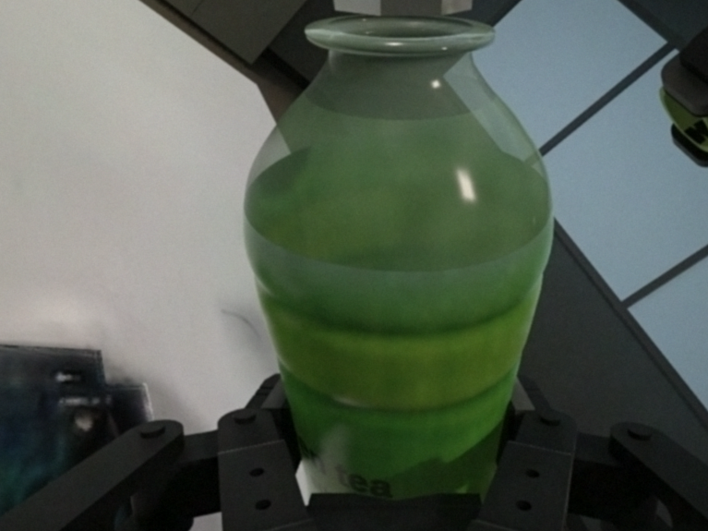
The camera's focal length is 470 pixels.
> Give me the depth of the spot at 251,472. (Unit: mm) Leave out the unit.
82
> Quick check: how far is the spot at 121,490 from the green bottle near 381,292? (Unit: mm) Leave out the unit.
61
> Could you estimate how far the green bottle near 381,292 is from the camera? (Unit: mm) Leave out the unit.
77
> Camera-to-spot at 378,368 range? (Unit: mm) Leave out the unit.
86
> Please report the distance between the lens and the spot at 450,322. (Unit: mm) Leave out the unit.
79
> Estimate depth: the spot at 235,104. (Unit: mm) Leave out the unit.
753
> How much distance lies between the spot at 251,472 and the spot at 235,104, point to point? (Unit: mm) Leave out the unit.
739
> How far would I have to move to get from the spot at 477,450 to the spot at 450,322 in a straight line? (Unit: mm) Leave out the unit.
48
